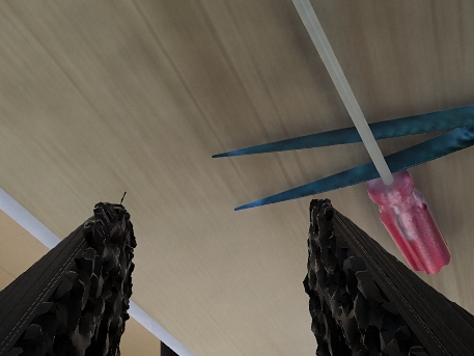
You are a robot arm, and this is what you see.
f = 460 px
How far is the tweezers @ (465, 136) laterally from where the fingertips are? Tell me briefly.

73 millimeters to the right, approximately.

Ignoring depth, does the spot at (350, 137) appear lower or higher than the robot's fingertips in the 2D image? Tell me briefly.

In the 2D image, the spot at (350, 137) appears higher than the robot's fingertips.

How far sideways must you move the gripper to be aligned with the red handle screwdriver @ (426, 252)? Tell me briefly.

Estimate: 71 millimeters to the right.

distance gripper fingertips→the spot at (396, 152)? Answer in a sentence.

It measures 77 millimeters.

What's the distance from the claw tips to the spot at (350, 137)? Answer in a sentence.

It measures 57 millimeters.

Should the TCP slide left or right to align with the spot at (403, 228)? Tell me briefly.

Hmm, right.

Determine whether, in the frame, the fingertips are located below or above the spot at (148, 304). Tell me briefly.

In the frame, the fingertips are above the spot at (148, 304).

